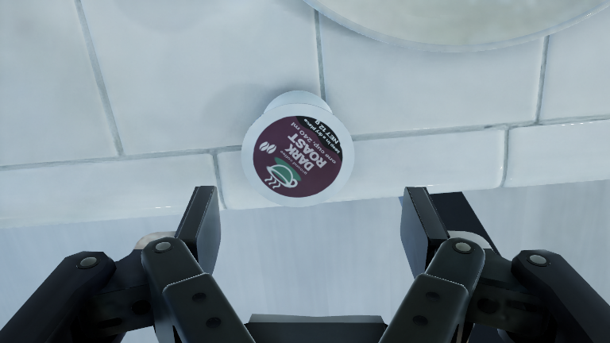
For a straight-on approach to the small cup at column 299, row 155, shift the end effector 0.5 cm left and 0.2 cm up.
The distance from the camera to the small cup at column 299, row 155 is 22.5 cm.
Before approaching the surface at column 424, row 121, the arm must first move 6.0 cm right and 0.1 cm up.
